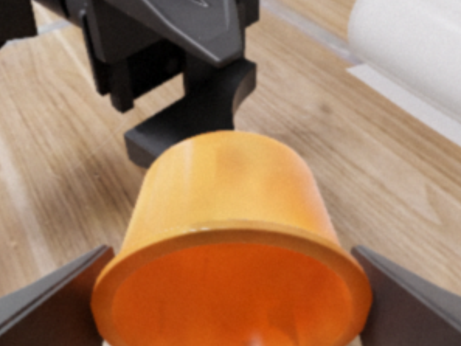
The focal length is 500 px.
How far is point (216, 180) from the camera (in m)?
0.107
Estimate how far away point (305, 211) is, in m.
0.106
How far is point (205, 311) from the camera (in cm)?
13.8
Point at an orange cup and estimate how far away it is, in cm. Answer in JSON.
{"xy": [244, 227], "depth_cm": 9.1}
